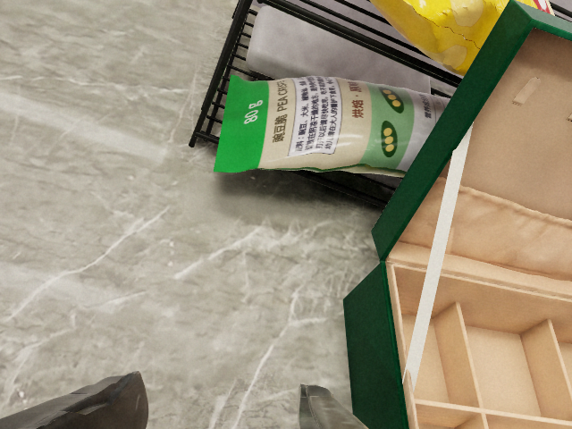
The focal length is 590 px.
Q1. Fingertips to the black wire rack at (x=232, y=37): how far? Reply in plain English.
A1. The fingertips are 316 mm from the black wire rack at (x=232, y=37).

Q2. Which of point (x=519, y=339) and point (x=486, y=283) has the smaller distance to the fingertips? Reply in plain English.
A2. Looks like point (x=486, y=283).

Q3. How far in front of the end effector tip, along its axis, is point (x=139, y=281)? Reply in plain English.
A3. 217 mm forward.

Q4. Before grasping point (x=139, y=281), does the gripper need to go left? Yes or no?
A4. yes

